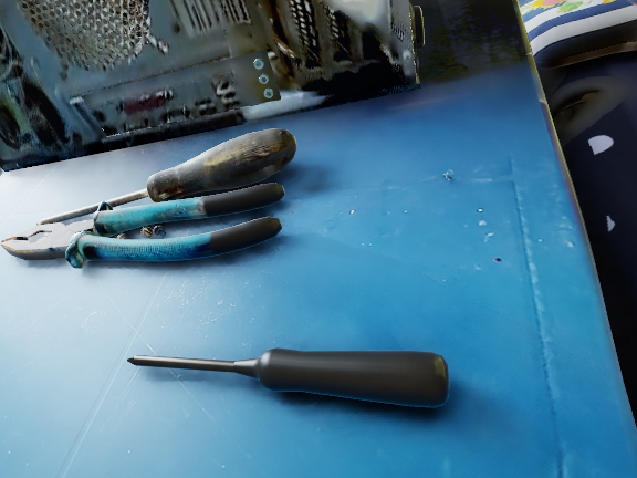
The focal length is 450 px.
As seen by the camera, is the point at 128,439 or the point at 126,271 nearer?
the point at 128,439

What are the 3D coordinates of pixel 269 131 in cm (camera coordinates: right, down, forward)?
(-2.9, -6.2, 25.7)

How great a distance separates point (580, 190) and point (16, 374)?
597mm

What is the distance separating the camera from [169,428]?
0.174 m

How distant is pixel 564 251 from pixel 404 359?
0.288 feet

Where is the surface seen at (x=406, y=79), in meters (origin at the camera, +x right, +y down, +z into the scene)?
(0.057, -0.106, 0.305)

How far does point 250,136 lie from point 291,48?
7.8cm

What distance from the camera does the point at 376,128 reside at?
11.38 inches

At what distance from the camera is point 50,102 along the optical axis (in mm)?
332

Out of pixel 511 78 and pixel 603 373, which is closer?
pixel 603 373

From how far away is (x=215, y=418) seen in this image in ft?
0.566

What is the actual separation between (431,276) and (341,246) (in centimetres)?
4.6

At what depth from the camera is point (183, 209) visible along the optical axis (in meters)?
0.256

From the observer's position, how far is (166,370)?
194 mm

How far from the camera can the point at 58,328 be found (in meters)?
0.228

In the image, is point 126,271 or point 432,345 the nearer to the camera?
point 432,345

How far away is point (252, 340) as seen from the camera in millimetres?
195
